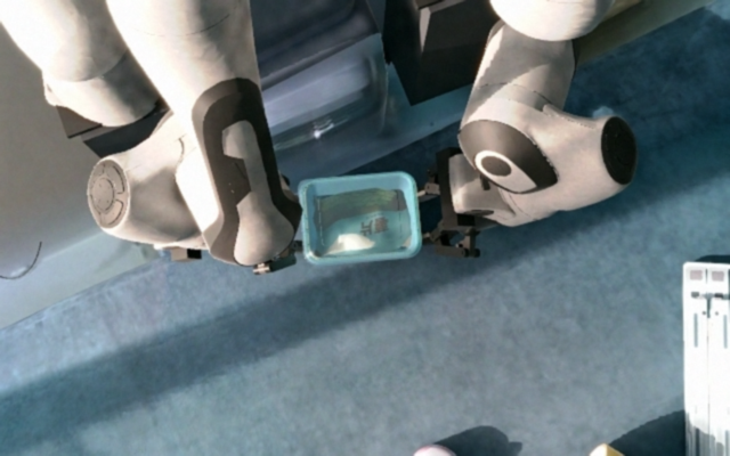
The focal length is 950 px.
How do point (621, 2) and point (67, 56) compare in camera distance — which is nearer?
point (67, 56)

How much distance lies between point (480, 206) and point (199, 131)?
0.371 meters

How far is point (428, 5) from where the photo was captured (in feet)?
4.273

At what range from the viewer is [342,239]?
1191 mm

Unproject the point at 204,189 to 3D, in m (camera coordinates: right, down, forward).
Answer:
(-0.153, -0.037, 0.915)

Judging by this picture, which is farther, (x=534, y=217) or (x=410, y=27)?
(x=410, y=27)

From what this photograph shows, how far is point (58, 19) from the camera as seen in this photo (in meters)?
0.884

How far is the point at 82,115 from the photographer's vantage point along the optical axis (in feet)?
4.144

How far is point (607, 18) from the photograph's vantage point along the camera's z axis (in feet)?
6.866

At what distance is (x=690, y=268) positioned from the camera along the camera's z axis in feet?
4.077

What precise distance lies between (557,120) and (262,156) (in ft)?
0.999

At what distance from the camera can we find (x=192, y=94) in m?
0.759

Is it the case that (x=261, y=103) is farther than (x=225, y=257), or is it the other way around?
(x=225, y=257)

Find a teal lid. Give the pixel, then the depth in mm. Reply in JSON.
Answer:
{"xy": [329, 214], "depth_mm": 1200}

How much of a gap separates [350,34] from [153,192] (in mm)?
505

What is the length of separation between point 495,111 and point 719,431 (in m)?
0.552

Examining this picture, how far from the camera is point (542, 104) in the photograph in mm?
950

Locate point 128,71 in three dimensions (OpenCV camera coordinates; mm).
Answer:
(-289, -192, 1168)
